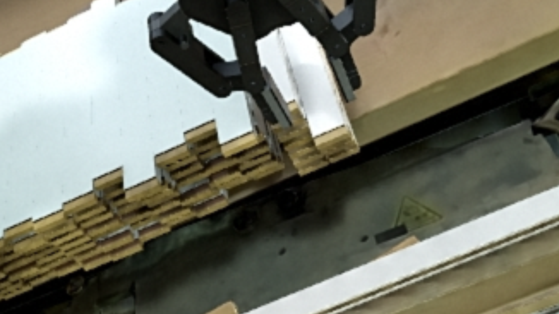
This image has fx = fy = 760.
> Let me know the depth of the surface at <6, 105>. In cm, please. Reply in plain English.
Close to 64.0 centimetres.
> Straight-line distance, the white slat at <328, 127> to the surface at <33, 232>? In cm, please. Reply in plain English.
~22.1 centimetres
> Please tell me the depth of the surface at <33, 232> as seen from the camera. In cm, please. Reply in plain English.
Somewhere near 53.6 centimetres.
